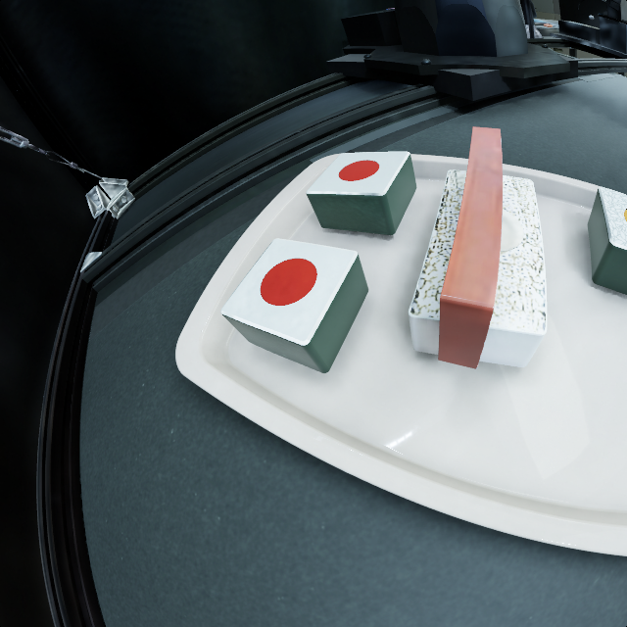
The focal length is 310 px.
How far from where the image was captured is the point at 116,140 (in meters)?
0.274

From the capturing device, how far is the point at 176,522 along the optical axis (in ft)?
0.286

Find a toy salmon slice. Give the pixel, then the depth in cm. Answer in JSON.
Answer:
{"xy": [477, 231], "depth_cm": 5.4}

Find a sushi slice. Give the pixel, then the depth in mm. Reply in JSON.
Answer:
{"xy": [362, 184], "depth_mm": 113}

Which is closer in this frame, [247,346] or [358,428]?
[358,428]

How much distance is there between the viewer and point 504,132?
0.154 m

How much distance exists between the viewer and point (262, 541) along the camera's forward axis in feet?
0.252

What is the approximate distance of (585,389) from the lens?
65mm

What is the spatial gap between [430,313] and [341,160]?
9.4 cm

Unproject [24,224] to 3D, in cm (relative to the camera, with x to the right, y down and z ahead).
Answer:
(-24.1, -7.4, 16.5)

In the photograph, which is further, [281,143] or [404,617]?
[281,143]

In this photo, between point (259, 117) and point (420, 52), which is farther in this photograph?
point (259, 117)

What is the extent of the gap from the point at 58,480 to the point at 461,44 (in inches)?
16.01

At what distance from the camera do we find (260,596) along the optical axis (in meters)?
0.065

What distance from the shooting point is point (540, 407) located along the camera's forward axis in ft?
0.226

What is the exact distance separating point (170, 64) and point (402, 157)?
32.9cm

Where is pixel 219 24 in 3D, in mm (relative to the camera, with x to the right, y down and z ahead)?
(-110, -340, 233)

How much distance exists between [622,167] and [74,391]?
0.372 metres

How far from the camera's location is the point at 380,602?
0.056m
